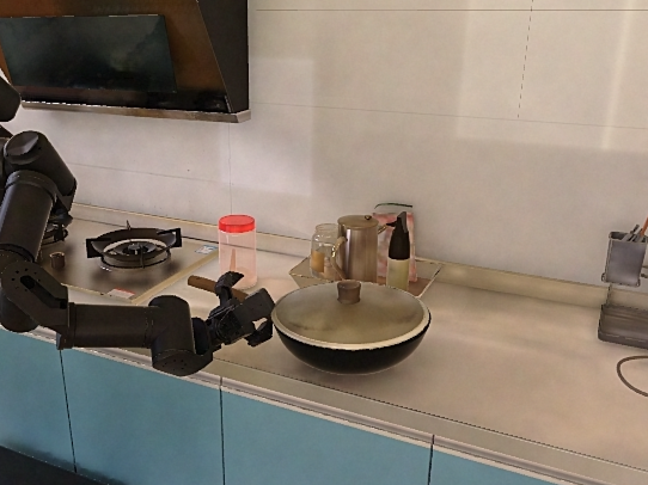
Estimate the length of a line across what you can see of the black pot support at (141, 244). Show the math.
True size ≈ 27.6 cm
Endpoints: (86, 244), (181, 244)
Size in the image = 181 - 86 = 95 px
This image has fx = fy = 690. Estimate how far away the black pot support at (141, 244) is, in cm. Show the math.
Depth = focal length * true size / size in the image = 690 * 27.6 / 95 = 200.5 cm
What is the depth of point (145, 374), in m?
1.656
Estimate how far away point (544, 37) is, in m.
1.578
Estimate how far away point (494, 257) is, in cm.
179.8
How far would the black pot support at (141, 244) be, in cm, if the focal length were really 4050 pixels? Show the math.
Depth = focal length * true size / size in the image = 4050 * 27.6 / 95 = 1176.6 cm
